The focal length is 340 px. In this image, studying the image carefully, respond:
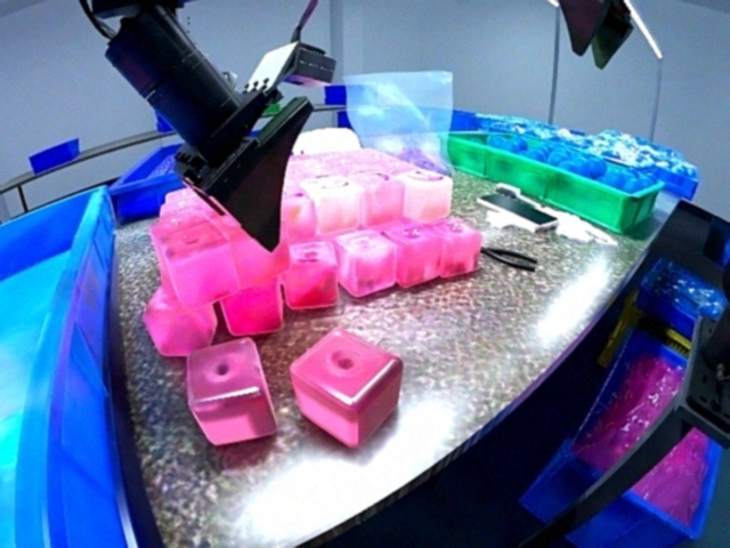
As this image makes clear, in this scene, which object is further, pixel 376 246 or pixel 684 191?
pixel 684 191

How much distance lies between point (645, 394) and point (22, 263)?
1.443 meters

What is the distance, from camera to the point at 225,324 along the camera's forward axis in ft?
1.082

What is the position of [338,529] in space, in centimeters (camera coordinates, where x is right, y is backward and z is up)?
(-1.7, -17.1, -16.2)

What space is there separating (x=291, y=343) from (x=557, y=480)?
2.428 feet

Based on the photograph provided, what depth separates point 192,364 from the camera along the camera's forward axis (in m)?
0.211

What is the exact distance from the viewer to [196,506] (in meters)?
0.167

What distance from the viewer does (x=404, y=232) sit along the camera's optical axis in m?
0.393

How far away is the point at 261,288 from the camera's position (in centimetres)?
29.3

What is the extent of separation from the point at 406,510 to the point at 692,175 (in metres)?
1.572

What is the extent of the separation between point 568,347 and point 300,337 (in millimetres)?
271

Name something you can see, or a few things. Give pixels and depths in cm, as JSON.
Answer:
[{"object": "green crate", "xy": [529, 176], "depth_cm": 68.8}, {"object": "pink cube", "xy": [345, 405], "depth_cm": 18.9}]

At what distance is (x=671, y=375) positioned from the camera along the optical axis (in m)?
0.708

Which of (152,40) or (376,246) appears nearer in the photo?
(152,40)

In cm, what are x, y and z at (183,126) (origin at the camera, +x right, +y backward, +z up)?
(-13.1, -20.3, 10.6)

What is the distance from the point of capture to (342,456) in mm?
210

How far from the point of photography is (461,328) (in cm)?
32.6

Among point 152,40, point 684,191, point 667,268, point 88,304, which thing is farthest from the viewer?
point 667,268
